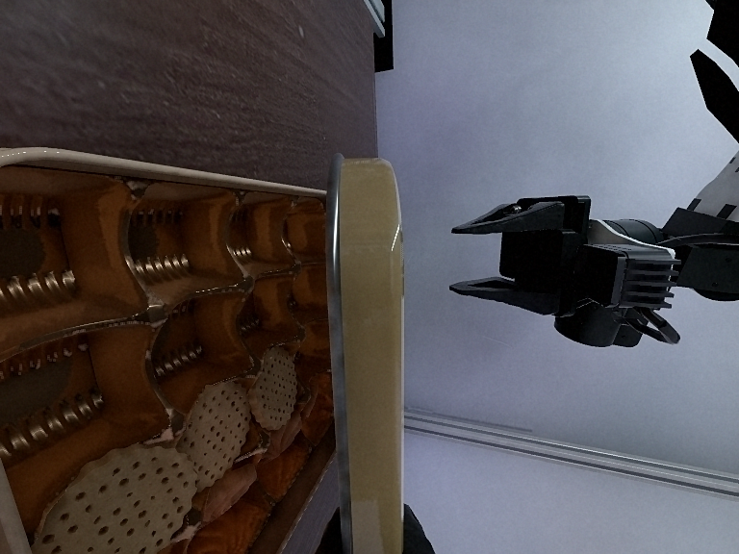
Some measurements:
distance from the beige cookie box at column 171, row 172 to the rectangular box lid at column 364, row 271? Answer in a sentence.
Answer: The actual distance between the beige cookie box at column 171, row 172 and the rectangular box lid at column 364, row 271 is close to 3.0 inches.
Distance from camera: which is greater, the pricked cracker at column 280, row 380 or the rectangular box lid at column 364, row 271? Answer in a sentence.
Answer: Of the pricked cracker at column 280, row 380 and the rectangular box lid at column 364, row 271, the one sitting further away is the pricked cracker.
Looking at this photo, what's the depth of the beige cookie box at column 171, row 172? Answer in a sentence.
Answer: The estimated depth of the beige cookie box at column 171, row 172 from the camera is 3.4 inches.
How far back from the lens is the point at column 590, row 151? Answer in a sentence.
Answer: In this image, the depth of the point at column 590, row 151 is roughly 17.0 inches.
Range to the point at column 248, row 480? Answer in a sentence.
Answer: From where the picture was taken, the point at column 248, row 480 is about 5.9 inches away.
